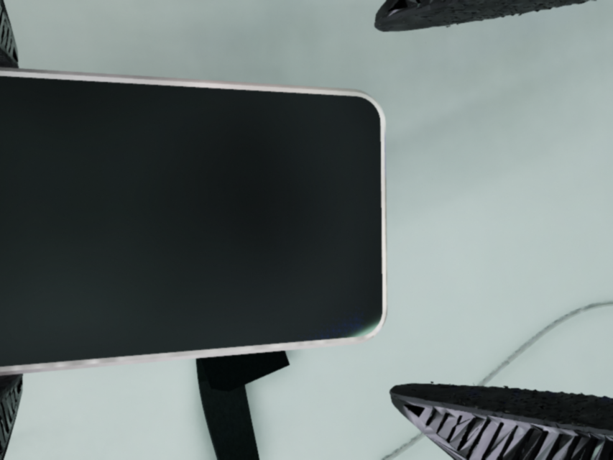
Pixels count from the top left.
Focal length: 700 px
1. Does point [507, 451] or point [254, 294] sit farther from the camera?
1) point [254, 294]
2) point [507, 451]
1) point [254, 294]
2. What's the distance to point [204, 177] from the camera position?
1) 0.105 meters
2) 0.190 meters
2) 0.190 meters
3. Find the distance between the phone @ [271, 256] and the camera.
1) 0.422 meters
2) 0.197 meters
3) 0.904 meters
2) 0.197 meters
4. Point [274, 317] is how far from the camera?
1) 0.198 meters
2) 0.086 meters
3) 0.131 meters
1) 0.198 meters
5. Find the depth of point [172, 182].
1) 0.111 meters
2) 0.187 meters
2) 0.187 meters
